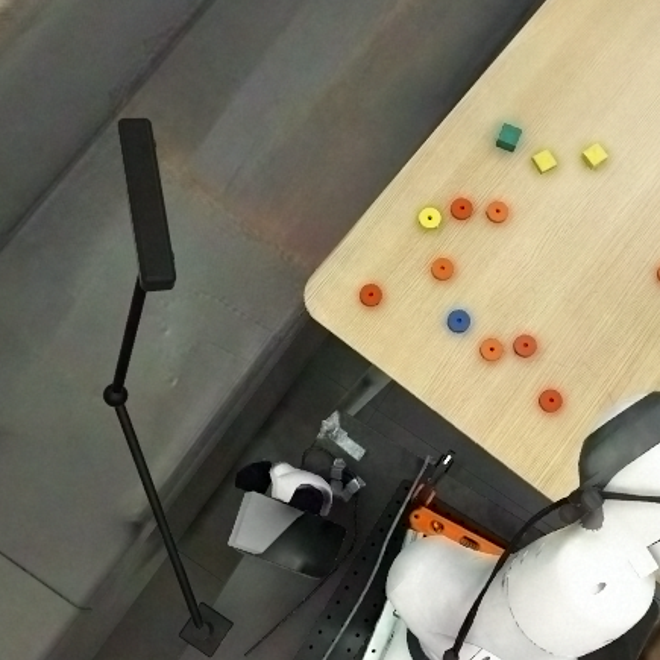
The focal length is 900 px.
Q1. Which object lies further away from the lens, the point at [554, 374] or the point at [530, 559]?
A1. The point at [554, 374]

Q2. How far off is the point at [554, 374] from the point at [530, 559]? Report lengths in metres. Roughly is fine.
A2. 0.7 m

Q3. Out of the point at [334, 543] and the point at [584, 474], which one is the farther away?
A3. The point at [334, 543]

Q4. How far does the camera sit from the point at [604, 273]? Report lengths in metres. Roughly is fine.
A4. 1.5 m

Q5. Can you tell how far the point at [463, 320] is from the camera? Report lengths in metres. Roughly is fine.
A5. 1.4 m

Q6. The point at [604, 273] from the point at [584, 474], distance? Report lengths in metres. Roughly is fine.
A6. 0.8 m

